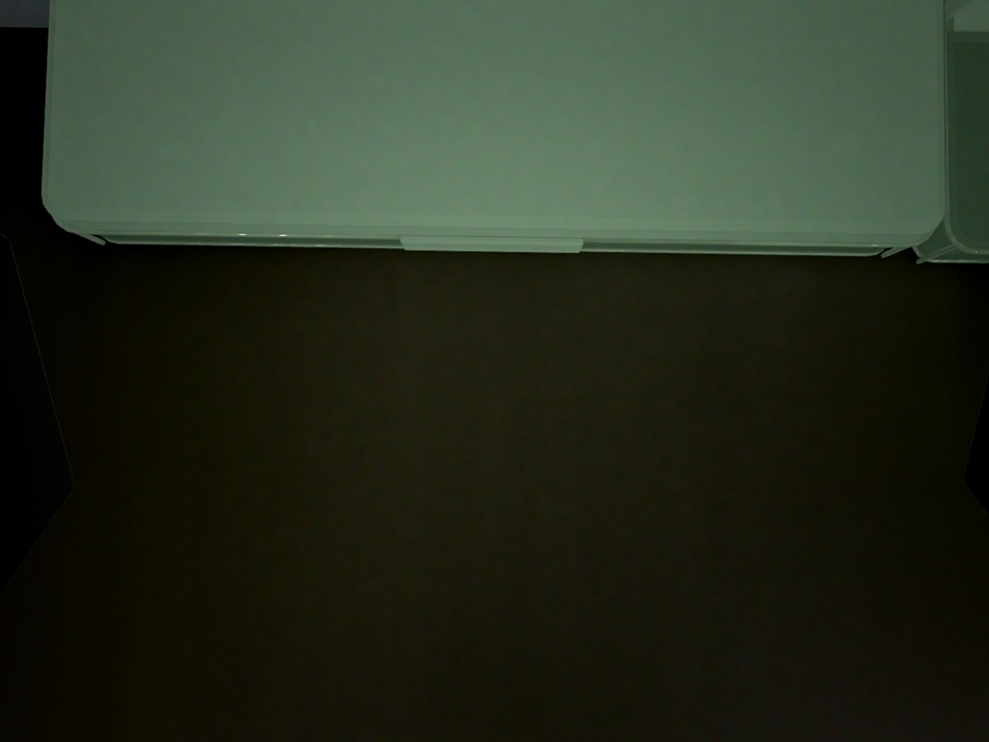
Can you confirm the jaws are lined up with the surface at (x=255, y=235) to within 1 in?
No.
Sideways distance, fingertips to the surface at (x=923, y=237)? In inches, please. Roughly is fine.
Right 3 in.
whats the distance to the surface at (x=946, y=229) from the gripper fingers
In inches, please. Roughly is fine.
6 in.
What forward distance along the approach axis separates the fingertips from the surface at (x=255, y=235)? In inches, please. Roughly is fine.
5 in.
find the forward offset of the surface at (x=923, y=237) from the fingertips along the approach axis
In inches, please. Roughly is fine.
5 in.
